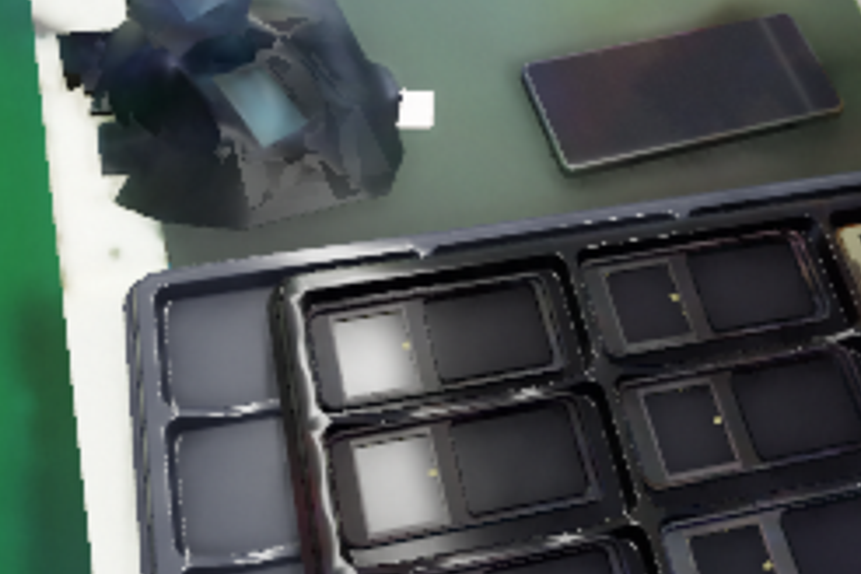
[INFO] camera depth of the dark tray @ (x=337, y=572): 21 in
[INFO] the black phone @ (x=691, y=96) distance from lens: 29 in
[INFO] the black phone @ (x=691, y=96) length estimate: 6 in
